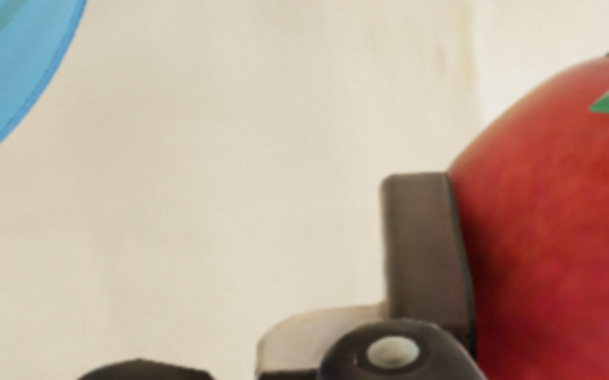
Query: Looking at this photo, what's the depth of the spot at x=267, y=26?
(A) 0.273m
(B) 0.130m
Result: A
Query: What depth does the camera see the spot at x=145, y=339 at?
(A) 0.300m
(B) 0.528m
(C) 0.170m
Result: A
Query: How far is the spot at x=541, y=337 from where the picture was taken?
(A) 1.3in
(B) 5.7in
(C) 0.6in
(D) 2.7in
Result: B
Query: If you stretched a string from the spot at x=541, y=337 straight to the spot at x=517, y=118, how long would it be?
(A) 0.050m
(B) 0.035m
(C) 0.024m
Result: C
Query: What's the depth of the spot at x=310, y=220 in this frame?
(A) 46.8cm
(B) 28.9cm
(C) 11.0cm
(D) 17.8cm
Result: B
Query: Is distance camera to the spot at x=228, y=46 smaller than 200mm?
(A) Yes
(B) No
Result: B
